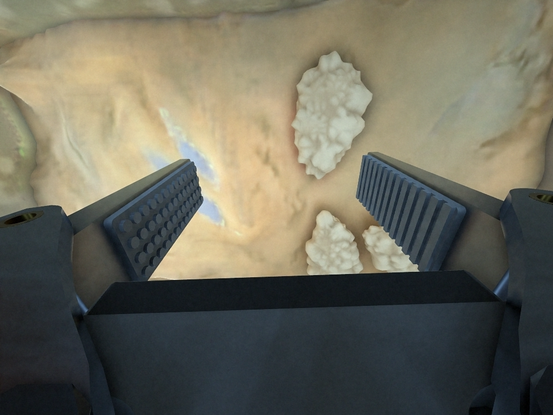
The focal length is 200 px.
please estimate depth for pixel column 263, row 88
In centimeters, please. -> 17.8 cm
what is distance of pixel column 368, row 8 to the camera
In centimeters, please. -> 14.8 cm
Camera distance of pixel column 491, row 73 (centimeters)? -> 15.2 cm
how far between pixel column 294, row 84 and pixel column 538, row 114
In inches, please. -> 7.7 in
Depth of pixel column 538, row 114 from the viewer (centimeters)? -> 15.8 cm
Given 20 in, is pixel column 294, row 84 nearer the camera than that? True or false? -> true
